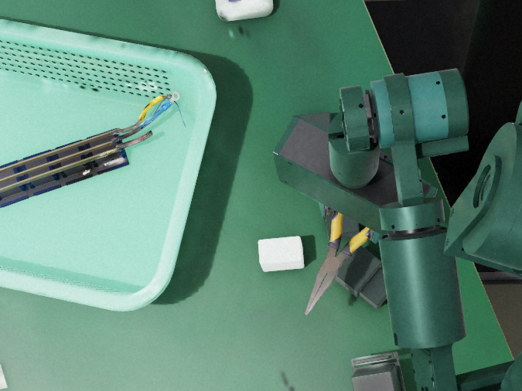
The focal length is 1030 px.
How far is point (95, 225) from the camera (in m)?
1.262
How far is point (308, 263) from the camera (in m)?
1.237
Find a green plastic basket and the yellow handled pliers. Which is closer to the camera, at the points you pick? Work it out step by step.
Green plastic basket: at (92, 249), depth: about 125.5 cm
Yellow handled pliers: at (324, 277), depth: about 110.0 cm
Comparison: 110.0 < 125.5
Closer to the camera: yellow handled pliers
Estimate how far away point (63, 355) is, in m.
1.227
